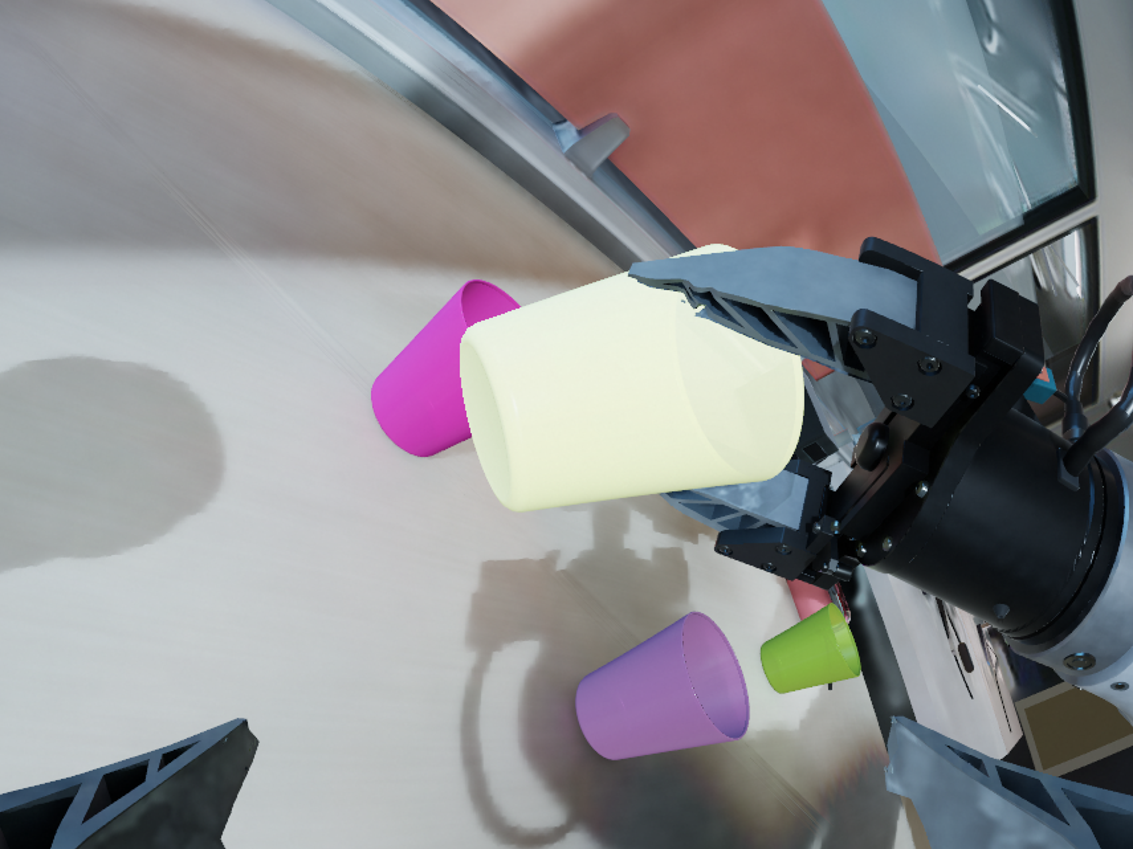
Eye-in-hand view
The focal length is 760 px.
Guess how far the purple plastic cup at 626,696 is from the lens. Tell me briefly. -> Measured from the camera, the purple plastic cup at 626,696 is 40.9 cm away.
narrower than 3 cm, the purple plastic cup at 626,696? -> no
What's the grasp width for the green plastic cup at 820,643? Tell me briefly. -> The physical width of the green plastic cup at 820,643 comes out to 6.3 cm.
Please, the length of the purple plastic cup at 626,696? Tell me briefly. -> The estimate for the length of the purple plastic cup at 626,696 is 10.2 cm.
